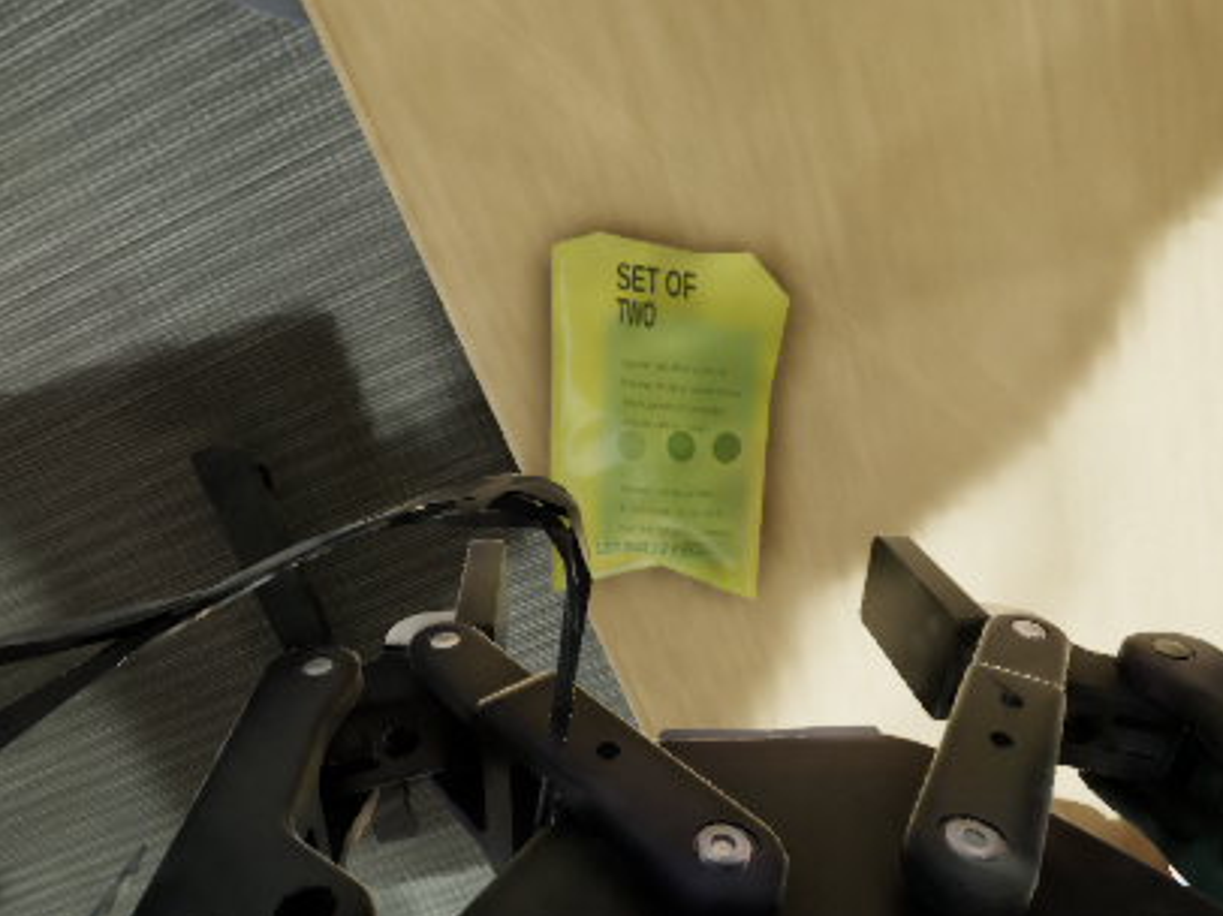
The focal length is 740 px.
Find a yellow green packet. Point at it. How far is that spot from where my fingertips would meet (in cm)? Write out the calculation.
Where the fingertips would meet: pixel (681, 556), depth ≈ 17.2 cm
Yellow green packet: pixel (691, 390), depth ≈ 19.4 cm
Forward = object depth − fingertip depth = 19.4 − 17.2 = 2.2 cm
Right of the fingertips ≈ 0.6 cm
Down from the fingertips ≈ -4.3 cm
Straight-line distance = √(forward² + right² + down²) = √(2.2² + 0.6² + (-4.3)²) = 4.9 cm
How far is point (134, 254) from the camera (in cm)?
88.1
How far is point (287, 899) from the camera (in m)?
0.073
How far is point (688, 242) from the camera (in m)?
0.188
